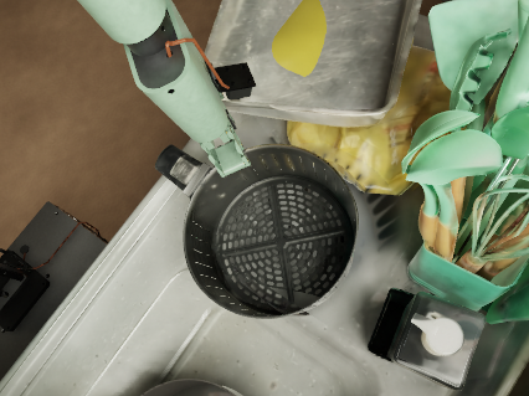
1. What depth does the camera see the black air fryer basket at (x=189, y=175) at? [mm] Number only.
516
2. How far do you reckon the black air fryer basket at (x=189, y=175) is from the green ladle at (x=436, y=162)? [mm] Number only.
326
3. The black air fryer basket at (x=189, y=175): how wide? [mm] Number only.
240
